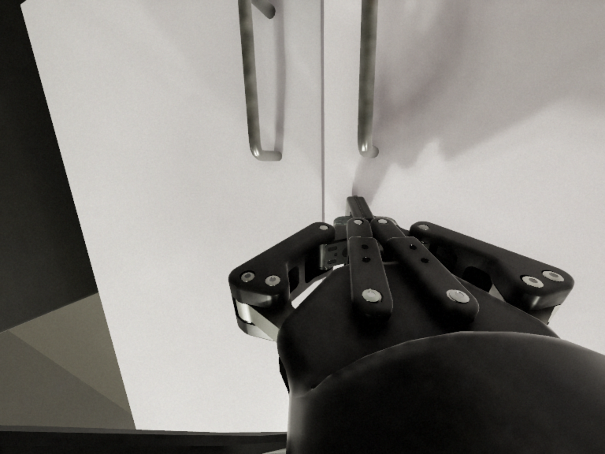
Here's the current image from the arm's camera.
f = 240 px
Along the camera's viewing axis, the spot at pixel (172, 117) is twenty-three centimetres out.
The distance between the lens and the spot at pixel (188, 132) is twenty-three centimetres.
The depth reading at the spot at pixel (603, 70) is eleven centimetres.
